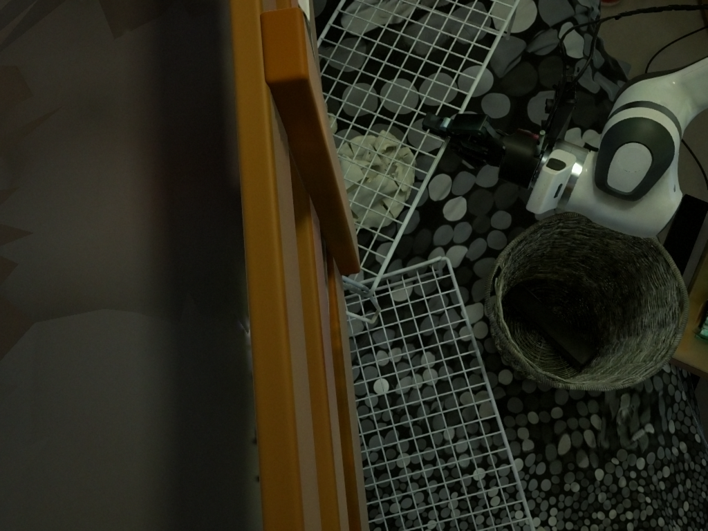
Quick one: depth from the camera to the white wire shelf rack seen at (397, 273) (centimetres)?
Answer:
About 124.7 centimetres.
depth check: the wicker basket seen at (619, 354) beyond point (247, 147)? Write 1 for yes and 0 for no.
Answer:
1
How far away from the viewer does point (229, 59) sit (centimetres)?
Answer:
Depth: 58.7 centimetres.
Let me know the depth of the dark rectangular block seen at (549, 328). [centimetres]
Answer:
It's about 132.4 centimetres away.
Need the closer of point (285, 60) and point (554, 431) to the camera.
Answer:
Point (285, 60) sits closer.
